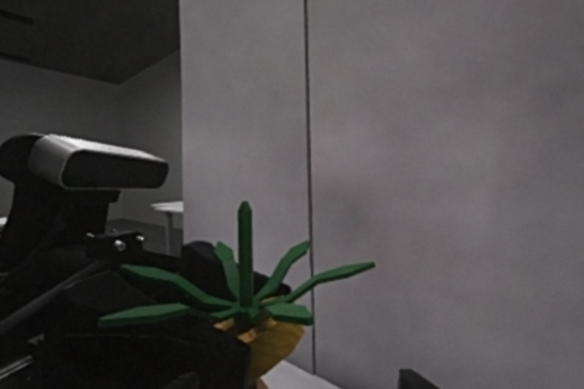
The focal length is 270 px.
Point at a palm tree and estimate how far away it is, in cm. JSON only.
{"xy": [286, 311], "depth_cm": 9.0}
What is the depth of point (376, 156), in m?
0.38
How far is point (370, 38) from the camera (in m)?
0.38
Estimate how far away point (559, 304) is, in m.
0.27
